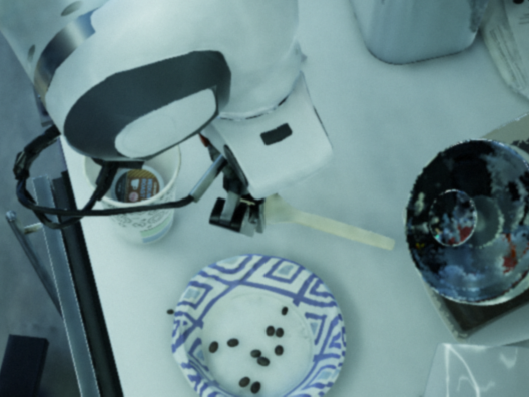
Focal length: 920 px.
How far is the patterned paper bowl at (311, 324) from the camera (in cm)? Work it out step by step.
True size ≈ 14.9 cm
Edges: (173, 325), (343, 325)
Size in the image = 343 - 173 = 170 px
Distance from the camera = focal length * true size / size in the image = 920 * 14.9 / 170 = 80.6 cm
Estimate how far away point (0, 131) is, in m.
1.973
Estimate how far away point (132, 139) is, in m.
0.565
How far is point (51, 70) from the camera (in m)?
0.562
